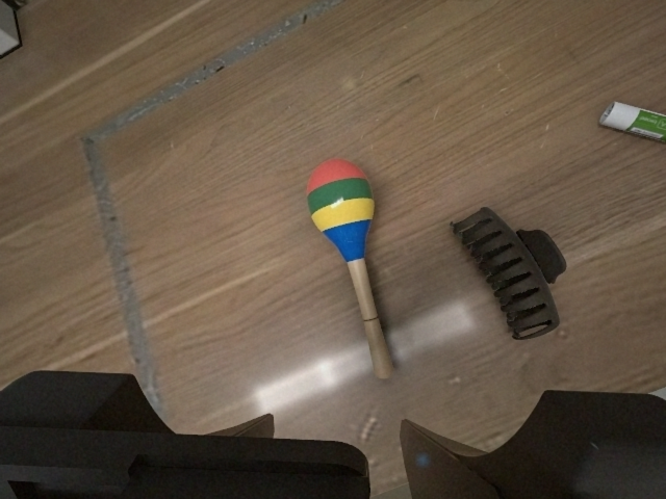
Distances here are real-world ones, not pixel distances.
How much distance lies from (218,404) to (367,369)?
145mm

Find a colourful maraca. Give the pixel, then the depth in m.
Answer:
(340, 183), 0.245 m

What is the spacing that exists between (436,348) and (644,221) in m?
0.194

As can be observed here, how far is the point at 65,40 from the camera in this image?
16.60 inches

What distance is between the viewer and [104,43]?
1.331 feet

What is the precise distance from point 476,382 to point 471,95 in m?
0.259

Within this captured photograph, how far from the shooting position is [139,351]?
316mm

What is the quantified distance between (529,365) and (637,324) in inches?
3.34

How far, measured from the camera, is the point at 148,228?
0.341 metres

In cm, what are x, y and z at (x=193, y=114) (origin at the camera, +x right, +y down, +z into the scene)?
(-16.0, -15.4, 35.7)

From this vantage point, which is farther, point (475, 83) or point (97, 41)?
point (97, 41)

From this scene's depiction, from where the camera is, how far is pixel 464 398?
9.91 inches

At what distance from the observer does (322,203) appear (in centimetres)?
24.9

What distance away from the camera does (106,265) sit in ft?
1.124

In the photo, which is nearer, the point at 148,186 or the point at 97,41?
the point at 148,186

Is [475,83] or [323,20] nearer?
[475,83]

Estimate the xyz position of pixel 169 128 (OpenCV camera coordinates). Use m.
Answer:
(-0.189, -0.140, 0.360)

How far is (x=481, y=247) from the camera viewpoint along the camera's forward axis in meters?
0.245
